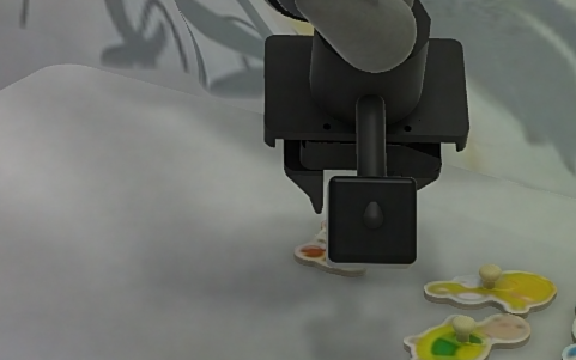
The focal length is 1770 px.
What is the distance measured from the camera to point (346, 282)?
95.2 cm

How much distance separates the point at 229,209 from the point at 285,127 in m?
0.155

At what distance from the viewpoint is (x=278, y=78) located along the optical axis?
0.898m

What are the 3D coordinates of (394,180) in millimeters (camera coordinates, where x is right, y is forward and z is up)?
(50, 838, 0)

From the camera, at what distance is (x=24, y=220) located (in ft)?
3.281

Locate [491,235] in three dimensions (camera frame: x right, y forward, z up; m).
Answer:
(0.116, 1.010, -0.031)

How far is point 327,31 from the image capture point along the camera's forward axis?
809mm

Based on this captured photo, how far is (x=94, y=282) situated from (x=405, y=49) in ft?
0.725

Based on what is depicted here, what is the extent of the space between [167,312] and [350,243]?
0.130 meters

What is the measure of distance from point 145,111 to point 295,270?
0.745 ft

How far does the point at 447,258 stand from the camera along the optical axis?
0.982m

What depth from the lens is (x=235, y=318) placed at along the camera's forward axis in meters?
0.912

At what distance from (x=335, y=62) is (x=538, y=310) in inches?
7.23

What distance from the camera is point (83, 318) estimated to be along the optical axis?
905 millimetres

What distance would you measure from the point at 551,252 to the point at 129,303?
0.793 feet

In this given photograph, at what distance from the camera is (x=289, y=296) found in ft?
3.072

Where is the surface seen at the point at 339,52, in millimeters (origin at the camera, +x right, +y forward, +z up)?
(24, 834, 60)

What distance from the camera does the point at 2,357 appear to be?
868 mm
